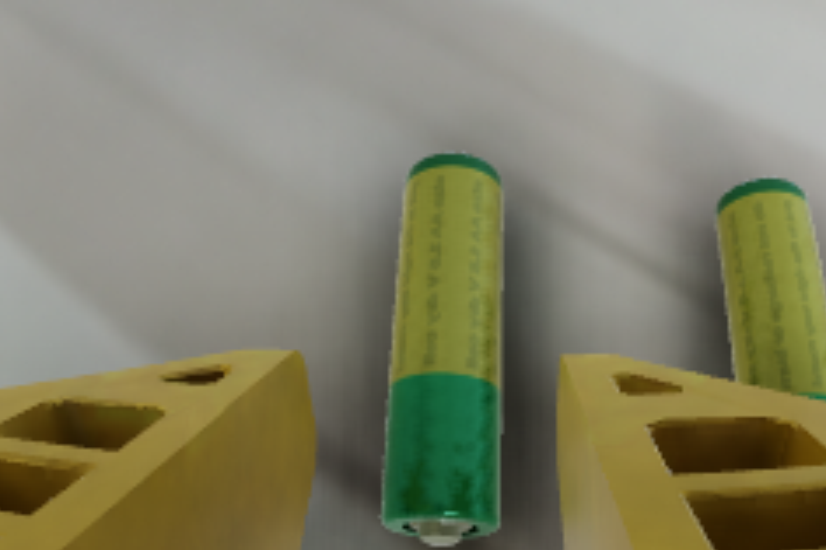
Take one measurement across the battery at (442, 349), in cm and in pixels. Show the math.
Actual size ≈ 1.3 cm
Opposite edges: (392, 349), (500, 350)
Apparent size = √((500 − 392)² + (350 − 349)²) = 108 px
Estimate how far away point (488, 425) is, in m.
0.094
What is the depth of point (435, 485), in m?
0.087
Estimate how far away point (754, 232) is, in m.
0.108
